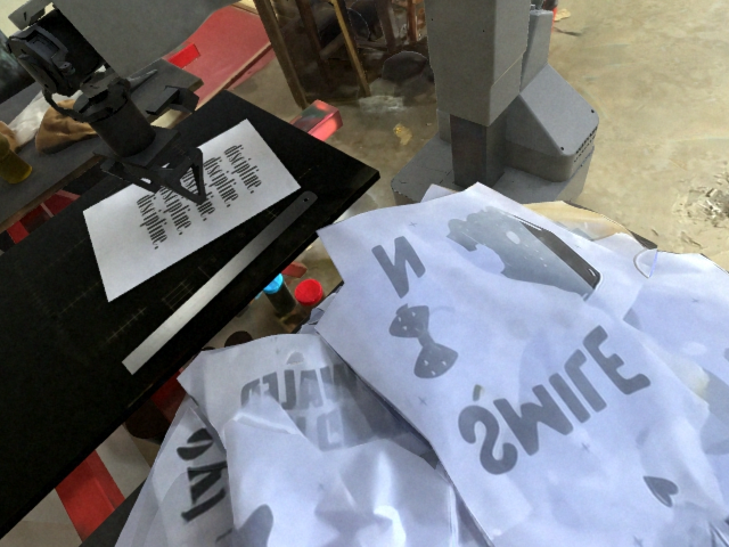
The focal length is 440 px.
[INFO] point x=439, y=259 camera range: 417mm.
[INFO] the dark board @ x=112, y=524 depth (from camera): 431mm.
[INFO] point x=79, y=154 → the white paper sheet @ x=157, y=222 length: 296mm.
